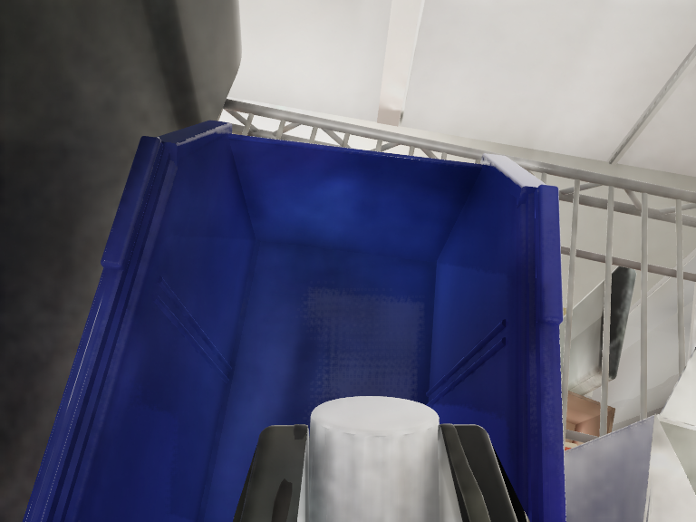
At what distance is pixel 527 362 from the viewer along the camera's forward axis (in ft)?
0.56

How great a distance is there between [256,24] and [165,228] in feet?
3.25

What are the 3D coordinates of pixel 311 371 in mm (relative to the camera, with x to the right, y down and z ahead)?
(-18, 54, 291)

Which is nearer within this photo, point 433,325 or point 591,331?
point 433,325

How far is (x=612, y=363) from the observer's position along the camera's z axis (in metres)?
0.52

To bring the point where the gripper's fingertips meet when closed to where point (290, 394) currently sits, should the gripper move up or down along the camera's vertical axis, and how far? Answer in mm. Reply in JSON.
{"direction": "down", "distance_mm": 30}

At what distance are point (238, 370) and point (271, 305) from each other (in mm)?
36

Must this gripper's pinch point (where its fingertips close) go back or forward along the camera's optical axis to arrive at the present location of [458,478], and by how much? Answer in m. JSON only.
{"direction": "back", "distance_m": 0.017}

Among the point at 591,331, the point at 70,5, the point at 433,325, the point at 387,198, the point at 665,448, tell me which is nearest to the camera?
the point at 665,448

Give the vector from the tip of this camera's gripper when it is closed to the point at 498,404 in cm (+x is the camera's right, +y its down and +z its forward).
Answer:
(4.3, 1.0, 9.1)

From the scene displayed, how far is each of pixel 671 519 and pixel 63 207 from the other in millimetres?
210

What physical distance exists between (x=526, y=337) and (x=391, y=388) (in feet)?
0.41

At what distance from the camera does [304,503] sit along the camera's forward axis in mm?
82

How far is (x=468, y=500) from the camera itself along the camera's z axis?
0.07 meters

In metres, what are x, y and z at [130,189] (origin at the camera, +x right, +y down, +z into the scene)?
(-0.066, -0.022, 0.181)

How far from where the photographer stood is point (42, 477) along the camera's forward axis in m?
0.15

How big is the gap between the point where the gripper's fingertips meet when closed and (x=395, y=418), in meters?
0.01

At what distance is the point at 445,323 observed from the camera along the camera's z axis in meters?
0.28

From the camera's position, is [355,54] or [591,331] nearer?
[591,331]

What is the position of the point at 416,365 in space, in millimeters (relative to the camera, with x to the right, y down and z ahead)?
(34, 52, 295)

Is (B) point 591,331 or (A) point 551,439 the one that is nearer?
(A) point 551,439

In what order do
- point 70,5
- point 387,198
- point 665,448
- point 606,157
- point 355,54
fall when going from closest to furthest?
point 665,448
point 70,5
point 387,198
point 355,54
point 606,157

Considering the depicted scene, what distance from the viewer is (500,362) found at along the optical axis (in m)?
0.19

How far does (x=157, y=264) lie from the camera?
0.19 metres

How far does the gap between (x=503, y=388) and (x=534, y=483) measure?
0.03 meters

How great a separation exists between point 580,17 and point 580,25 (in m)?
0.02

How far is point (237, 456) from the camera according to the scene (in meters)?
0.27
